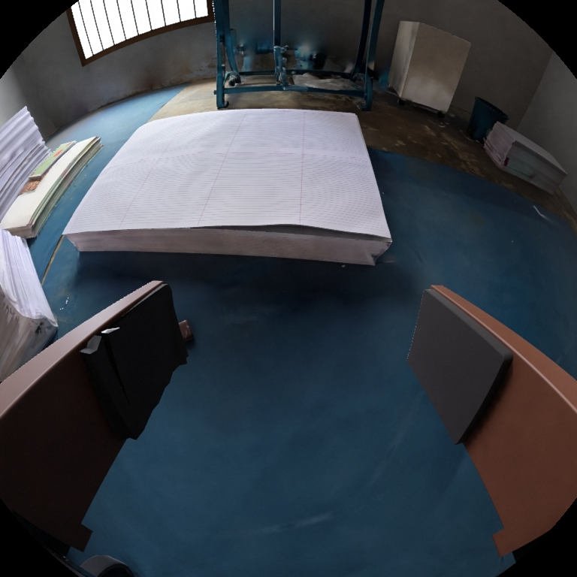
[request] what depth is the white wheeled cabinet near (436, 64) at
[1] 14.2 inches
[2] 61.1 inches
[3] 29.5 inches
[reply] [3] 29.5 inches
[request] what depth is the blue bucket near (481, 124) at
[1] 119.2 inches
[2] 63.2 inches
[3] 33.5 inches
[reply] [3] 33.5 inches
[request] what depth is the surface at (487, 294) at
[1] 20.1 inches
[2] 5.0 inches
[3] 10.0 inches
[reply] [1] 20.1 inches
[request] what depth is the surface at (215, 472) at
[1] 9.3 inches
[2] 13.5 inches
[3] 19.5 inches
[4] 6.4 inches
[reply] [2] 13.5 inches
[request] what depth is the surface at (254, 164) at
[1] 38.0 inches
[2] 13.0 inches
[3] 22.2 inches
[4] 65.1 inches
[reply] [3] 22.2 inches
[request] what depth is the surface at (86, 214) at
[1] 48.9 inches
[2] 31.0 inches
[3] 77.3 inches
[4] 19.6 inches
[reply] [4] 19.6 inches
